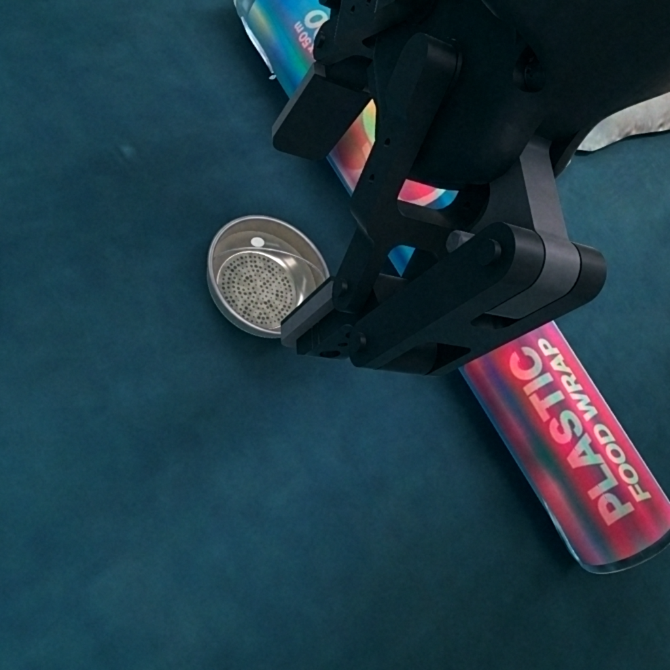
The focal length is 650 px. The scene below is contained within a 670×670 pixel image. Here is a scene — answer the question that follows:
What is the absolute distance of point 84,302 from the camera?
0.737ft

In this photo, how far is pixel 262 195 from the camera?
28.0 cm

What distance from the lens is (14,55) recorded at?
0.25 metres

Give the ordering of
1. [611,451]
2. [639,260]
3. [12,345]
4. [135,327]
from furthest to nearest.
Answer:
1. [639,260]
2. [611,451]
3. [135,327]
4. [12,345]

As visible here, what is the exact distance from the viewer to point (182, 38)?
0.958ft

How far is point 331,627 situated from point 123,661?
0.07 m

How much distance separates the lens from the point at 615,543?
256 millimetres

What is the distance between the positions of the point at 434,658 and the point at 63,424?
156 mm

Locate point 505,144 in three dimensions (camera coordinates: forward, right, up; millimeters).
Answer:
(127, 33, 37)

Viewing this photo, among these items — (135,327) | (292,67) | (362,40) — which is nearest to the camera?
(362,40)

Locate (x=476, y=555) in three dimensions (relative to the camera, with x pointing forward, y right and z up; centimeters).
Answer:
(26.4, 5.8, -9.0)

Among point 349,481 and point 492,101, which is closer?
point 492,101

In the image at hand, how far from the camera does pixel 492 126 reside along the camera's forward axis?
0.13 m

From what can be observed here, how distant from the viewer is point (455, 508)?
26.8cm

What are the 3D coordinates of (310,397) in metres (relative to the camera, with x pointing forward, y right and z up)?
(0.254, -0.010, -0.025)

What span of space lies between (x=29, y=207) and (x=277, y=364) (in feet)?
0.34

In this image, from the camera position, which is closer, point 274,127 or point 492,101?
point 492,101

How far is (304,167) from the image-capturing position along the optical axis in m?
0.30

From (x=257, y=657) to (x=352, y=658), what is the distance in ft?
0.12

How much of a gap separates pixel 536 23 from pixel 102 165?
18.6 centimetres

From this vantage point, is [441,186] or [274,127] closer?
[441,186]

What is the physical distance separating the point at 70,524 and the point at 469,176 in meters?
0.15

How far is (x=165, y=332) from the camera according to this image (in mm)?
235
